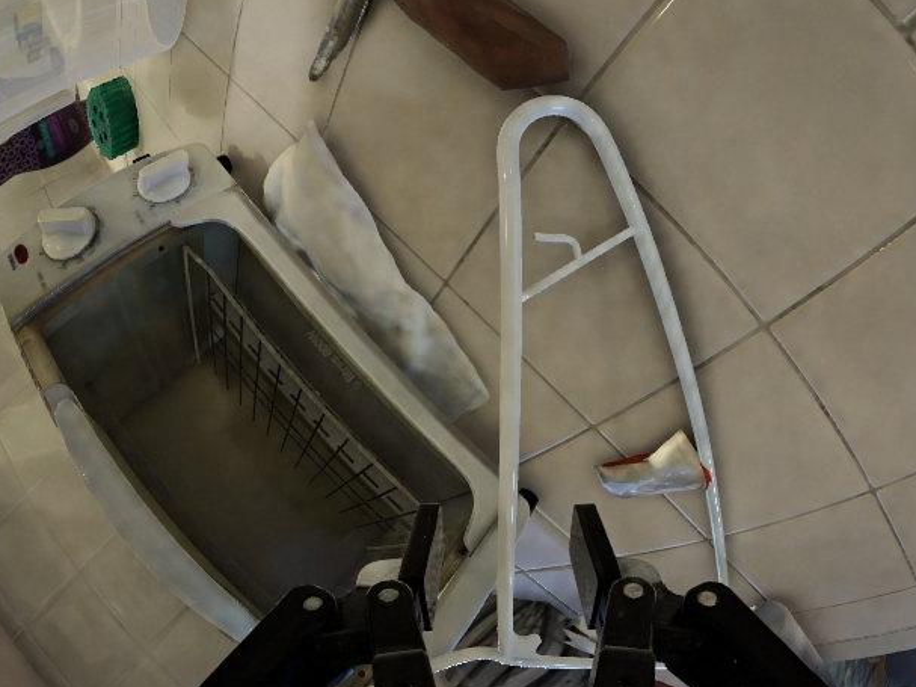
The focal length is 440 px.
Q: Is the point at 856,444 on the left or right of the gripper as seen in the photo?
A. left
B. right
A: B
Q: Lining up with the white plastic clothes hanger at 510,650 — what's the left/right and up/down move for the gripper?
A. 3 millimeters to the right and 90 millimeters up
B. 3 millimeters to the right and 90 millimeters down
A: B
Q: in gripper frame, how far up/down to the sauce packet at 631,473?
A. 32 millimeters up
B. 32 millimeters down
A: B
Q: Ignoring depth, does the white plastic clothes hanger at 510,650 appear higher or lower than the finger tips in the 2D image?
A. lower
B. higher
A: A
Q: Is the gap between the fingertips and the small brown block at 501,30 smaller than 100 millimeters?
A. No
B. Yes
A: A
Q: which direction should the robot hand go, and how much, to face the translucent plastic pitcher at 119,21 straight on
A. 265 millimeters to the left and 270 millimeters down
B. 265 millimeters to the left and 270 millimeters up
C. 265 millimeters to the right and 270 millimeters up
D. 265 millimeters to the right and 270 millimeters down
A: B
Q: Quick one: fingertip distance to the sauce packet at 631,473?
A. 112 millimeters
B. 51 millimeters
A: A
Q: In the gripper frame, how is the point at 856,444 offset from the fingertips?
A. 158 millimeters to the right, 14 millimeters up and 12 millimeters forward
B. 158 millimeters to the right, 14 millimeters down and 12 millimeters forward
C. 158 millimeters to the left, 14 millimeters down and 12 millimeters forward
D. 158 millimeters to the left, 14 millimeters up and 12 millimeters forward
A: A
